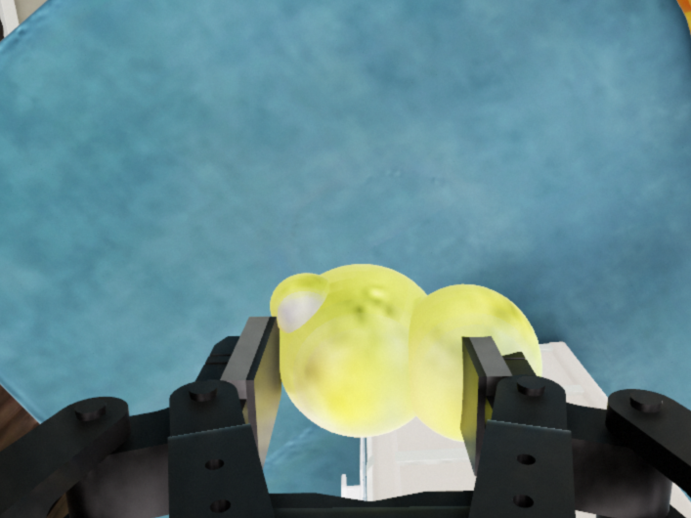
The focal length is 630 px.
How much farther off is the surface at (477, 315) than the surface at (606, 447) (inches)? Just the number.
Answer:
1.4
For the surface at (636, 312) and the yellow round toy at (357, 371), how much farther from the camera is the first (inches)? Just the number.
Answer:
11.3
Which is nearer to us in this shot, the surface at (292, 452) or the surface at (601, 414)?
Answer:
surface at (601, 414)
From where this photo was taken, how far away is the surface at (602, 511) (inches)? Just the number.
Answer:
4.3
